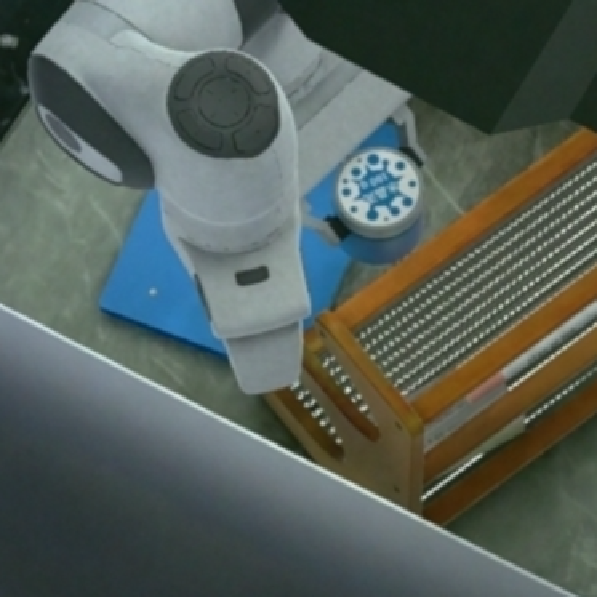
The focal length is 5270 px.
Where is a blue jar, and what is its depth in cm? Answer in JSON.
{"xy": [402, 244], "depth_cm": 374.9}
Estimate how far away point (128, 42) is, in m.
3.244
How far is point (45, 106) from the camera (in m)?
3.263
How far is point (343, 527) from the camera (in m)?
3.069
